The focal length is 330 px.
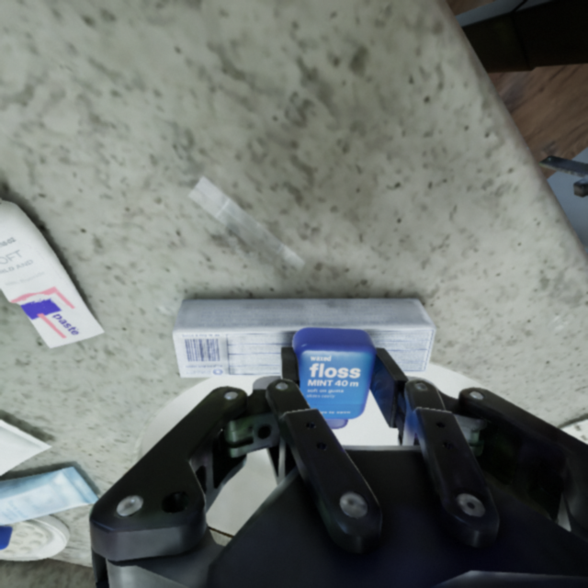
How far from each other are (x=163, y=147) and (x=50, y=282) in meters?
0.091

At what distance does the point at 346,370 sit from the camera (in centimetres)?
16.2

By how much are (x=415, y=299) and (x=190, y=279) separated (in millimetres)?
135

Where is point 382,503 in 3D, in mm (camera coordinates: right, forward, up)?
(20, 76, -48)

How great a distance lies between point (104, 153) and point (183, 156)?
3.5cm

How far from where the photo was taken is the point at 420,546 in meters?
0.067

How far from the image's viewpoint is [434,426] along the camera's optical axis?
95mm

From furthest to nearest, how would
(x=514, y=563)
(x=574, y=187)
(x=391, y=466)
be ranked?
(x=574, y=187) → (x=391, y=466) → (x=514, y=563)

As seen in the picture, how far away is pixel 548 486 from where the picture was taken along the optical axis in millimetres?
103

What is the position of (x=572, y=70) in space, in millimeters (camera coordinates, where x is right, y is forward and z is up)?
(755, 894, 606)

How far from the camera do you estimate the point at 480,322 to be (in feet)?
0.723

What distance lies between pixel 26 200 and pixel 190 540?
0.551ft

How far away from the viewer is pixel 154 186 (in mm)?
158

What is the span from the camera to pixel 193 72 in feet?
0.445

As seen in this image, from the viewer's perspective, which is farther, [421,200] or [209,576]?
[421,200]

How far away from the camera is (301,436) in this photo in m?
0.089

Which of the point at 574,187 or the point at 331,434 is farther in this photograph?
the point at 574,187
